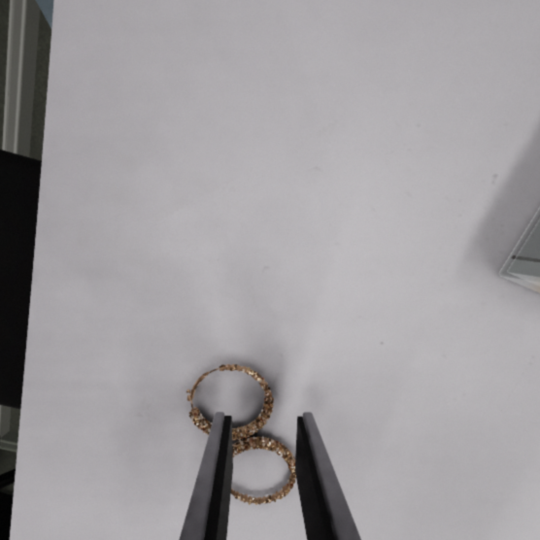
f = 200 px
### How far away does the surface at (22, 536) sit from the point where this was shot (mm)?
112

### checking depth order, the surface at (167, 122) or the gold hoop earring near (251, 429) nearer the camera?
surface at (167, 122)

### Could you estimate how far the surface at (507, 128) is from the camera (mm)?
98

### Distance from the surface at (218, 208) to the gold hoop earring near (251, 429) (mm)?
117

